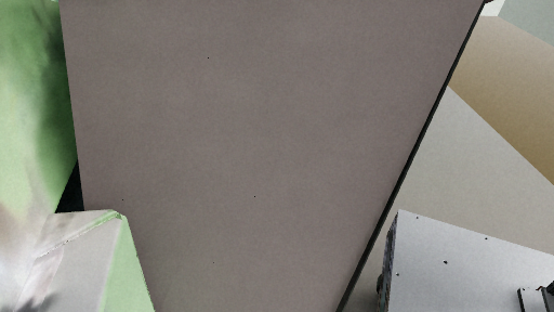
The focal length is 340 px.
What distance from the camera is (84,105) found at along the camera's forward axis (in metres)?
0.187

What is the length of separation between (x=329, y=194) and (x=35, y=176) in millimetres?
201

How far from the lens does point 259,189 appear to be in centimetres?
25.2

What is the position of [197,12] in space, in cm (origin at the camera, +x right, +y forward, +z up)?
(-3.8, 16.3, 6.8)

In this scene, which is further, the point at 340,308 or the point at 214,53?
the point at 340,308

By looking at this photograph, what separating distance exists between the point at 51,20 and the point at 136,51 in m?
0.132

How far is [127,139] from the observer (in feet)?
0.676

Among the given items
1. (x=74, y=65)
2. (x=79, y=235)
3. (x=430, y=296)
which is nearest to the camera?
(x=74, y=65)

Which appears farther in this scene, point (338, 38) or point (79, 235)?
point (79, 235)

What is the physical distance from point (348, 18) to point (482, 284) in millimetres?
1014

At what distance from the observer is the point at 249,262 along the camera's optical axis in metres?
0.317

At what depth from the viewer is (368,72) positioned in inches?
7.82

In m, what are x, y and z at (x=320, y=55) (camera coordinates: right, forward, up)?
(0.024, 0.187, 0.055)

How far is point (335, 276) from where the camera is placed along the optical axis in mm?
358

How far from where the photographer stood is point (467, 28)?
18.9cm

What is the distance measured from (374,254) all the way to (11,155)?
4.617ft

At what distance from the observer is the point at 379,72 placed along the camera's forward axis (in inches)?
7.86

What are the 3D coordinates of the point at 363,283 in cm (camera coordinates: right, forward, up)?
(33.0, 131.6, -48.7)

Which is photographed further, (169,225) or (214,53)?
(169,225)

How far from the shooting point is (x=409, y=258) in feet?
3.224

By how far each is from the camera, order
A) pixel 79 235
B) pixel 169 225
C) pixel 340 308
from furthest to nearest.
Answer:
pixel 340 308 → pixel 169 225 → pixel 79 235

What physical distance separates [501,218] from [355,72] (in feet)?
5.905

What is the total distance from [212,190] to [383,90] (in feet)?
0.437
